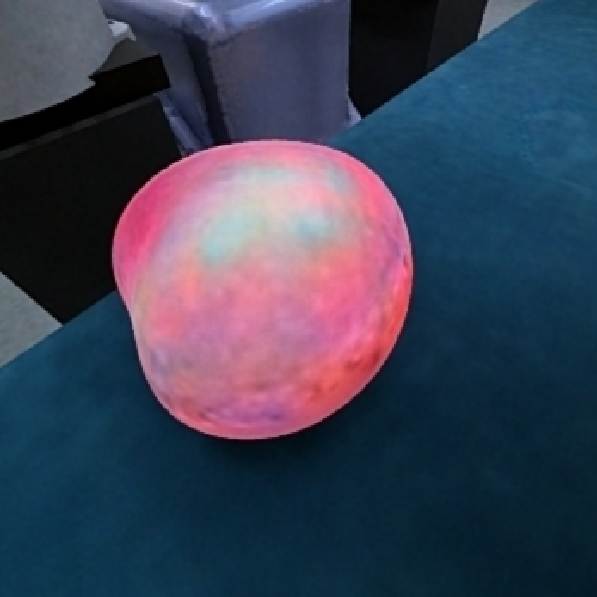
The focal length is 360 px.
(1) Before I do anything, I need to know how wide the pink peach is. (Unit: inches)
Solution: ~2.4 inches
(2) If I'm looking through this camera, how far away is the pink peach? (Unit: inches)
Solution: ~2.4 inches
